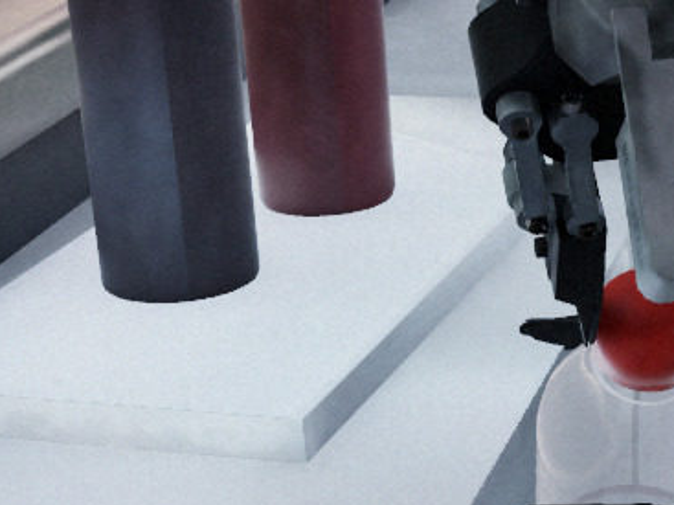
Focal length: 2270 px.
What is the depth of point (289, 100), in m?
1.06
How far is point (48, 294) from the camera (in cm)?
99.8
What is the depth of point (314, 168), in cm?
107.2
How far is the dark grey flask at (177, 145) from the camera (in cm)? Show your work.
Actual size ~ 6.9 cm
Edge pixels: (86, 155), (247, 139)
Apparent size = sqrt((247 - 86)**2 + (155 - 139)**2) = 162 px
Depth = focal length * actual size / apparent size = 2270 * 6.9 / 162 = 96.7 cm
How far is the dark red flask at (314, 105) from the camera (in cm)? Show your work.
Actual size ~ 6.6 cm
Edge pixels: (250, 110), (388, 101)
Apparent size = sqrt((388 - 250)**2 + (110 - 101)**2) = 138 px
Depth = focal length * actual size / apparent size = 2270 * 6.6 / 138 = 108.6 cm
